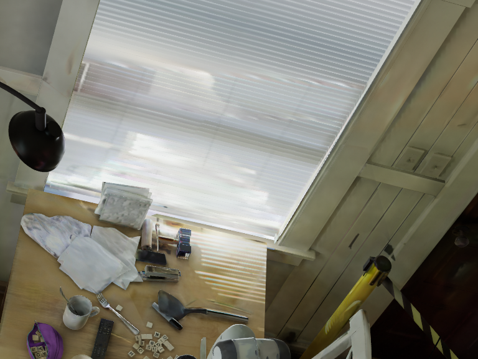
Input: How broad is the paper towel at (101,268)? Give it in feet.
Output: 0.6
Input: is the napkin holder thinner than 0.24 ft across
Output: No.
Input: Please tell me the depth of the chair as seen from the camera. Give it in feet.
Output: 12.7
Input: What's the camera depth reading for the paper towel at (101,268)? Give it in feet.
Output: 12.6
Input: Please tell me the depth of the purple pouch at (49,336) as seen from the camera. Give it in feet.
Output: 11.8
